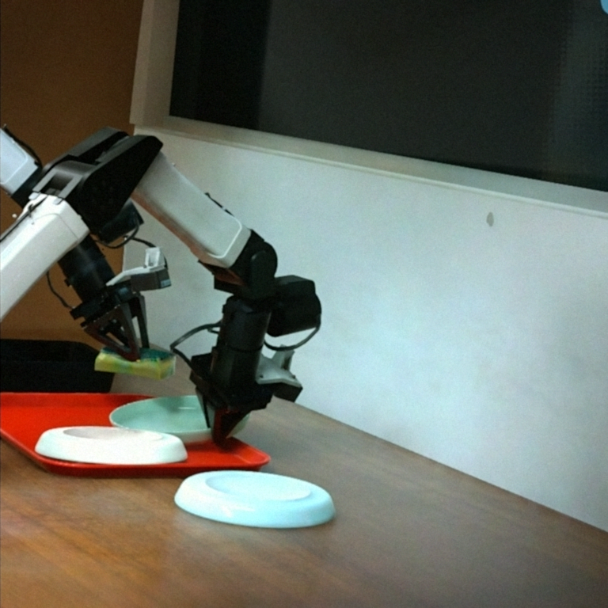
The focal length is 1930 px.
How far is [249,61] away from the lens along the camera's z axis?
307.6cm

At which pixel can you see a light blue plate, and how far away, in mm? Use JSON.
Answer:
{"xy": [287, 505], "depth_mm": 2126}

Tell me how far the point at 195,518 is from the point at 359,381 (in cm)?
64.4

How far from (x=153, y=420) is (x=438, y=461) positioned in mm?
381

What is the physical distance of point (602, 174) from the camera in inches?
91.92

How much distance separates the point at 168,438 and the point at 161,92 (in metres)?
1.094

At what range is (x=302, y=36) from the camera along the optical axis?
9.639ft

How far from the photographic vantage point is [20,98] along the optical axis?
3.218 metres

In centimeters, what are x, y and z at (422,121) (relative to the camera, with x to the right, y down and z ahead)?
(16.3, -25.2, 266.2)

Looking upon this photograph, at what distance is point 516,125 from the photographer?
248.1 cm

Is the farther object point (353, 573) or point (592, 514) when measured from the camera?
point (592, 514)

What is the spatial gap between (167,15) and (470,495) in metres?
1.241

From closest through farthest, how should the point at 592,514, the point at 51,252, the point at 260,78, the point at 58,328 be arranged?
the point at 51,252, the point at 592,514, the point at 260,78, the point at 58,328

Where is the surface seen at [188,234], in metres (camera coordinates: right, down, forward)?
(-0.136, -0.081, 2.256)

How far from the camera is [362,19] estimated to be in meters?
2.797

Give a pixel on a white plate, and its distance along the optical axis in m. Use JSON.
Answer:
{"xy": [86, 438], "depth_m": 2.288}

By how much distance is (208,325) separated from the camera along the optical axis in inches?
91.31

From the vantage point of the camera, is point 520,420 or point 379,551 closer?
point 379,551

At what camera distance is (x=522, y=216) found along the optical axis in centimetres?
240.4
